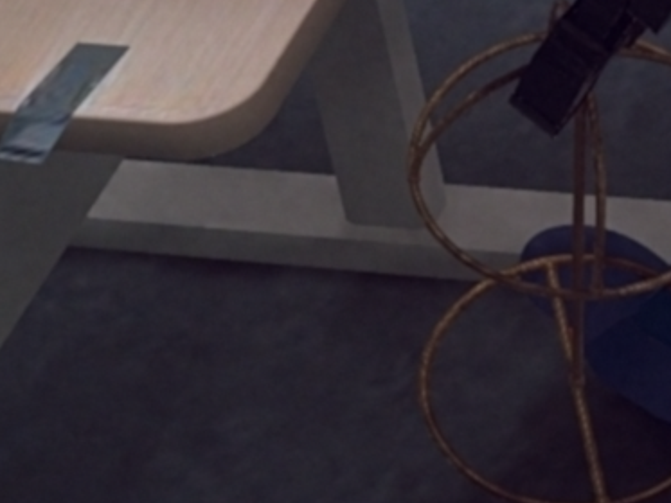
The distance from the camera to the spot at (258, 182) is 248 centimetres.
The gold wire stand @ (418, 157) has a depth from the camera of 191 centimetres.
Measured point to point, the spot at (387, 248) and the gold wire stand @ (418, 157) are 51 centimetres apart.
The vector from the spot at (196, 216) to the spot at (258, 182) has a length of 4 centimetres.
The distance separating the spot at (565, 40) and the spot at (220, 252) is roughly 70 centimetres.
The spot at (196, 216) lies at roughly 247 centimetres from the camera.
